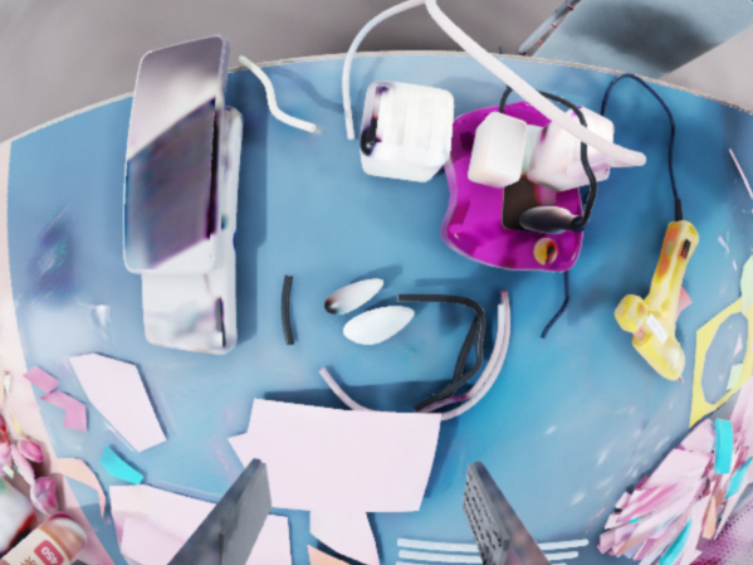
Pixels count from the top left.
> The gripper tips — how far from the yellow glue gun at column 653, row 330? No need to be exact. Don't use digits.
Nine inches.
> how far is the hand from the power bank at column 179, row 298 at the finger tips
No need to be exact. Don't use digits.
Six inches.
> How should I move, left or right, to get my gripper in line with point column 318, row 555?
Left.
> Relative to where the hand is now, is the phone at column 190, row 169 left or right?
Left.
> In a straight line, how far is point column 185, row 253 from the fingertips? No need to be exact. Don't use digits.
Six inches.
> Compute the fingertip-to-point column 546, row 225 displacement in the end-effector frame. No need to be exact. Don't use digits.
Right four inches, up four inches, forward one inch.
